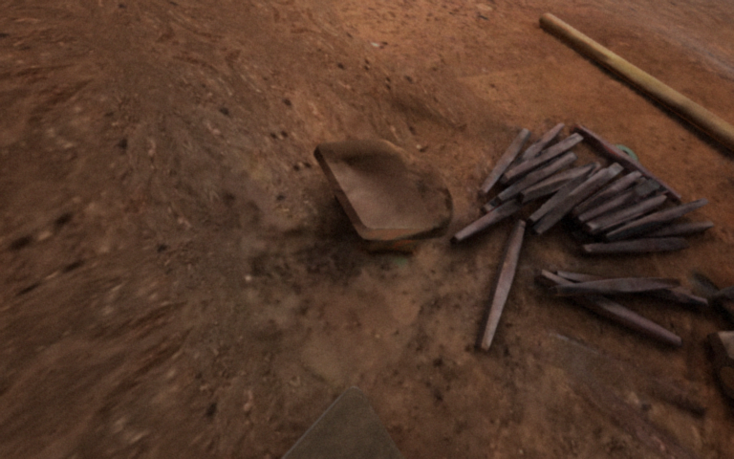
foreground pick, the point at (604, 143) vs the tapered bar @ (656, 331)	tapered bar @ (656, 331)
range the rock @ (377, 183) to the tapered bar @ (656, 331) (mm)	426
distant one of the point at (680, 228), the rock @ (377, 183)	point at (680, 228)
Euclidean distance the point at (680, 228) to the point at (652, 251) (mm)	67
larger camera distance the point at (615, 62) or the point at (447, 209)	point at (615, 62)
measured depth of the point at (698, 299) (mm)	428
